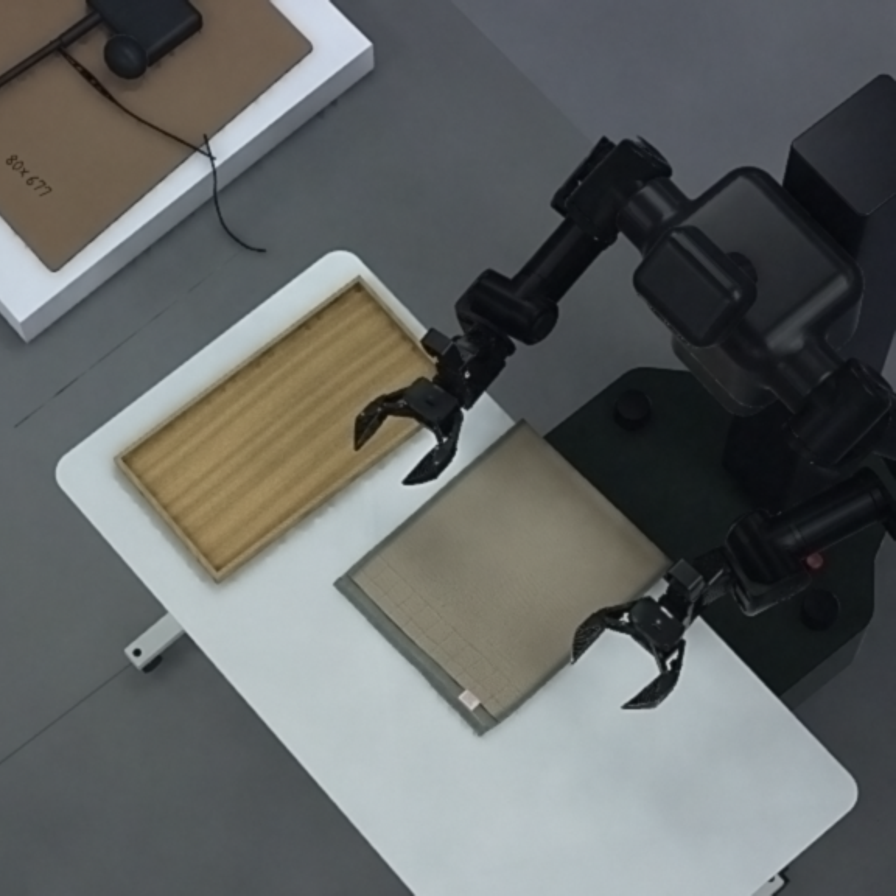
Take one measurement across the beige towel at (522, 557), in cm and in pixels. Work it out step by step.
Real size ≈ 39.5 cm
Edges: (409, 661), (596, 490)
Size in the image = √((596 - 409)² + (661 - 490)²) = 253 px
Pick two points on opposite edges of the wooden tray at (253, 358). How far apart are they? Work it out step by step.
Real size ≈ 48.7 cm
Edges: (117, 460), (362, 277)
Size in the image = √((362 - 117)² + (460 - 277)²) = 306 px
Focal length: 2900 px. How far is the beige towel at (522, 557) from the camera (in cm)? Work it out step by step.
Distance from the camera = focal length · real size / size in the image = 2900 · 39.5 / 253 = 452.8 cm
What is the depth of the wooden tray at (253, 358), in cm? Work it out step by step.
Distance from the camera = focal length · real size / size in the image = 2900 · 48.7 / 306 = 461.5 cm
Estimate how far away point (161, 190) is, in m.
5.451
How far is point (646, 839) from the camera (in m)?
4.226
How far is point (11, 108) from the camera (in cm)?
552.5
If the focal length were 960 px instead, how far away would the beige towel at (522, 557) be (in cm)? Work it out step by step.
Distance from the camera = focal length · real size / size in the image = 960 · 39.5 / 253 = 149.9 cm
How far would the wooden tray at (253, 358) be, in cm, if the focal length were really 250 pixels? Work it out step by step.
Distance from the camera = focal length · real size / size in the image = 250 · 48.7 / 306 = 39.8 cm
